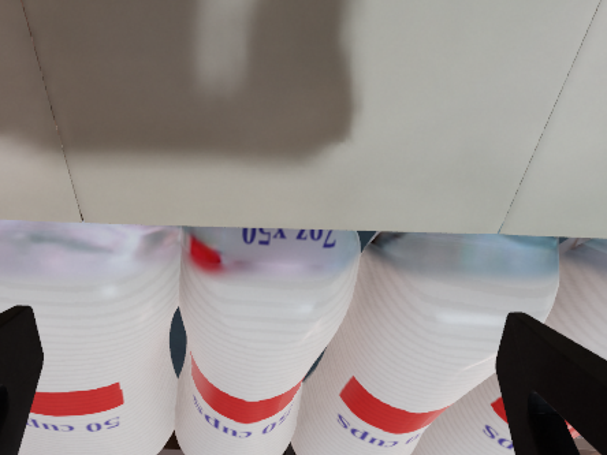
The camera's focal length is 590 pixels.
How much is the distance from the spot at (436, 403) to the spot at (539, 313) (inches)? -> About 3.3 in.
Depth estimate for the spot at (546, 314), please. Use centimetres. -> About 26.2 cm.
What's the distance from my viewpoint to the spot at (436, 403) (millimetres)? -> About 316 mm.
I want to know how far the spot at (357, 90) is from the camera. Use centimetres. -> About 15.5 cm.
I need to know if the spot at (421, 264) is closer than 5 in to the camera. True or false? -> False.
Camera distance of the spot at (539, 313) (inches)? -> About 10.2 in.
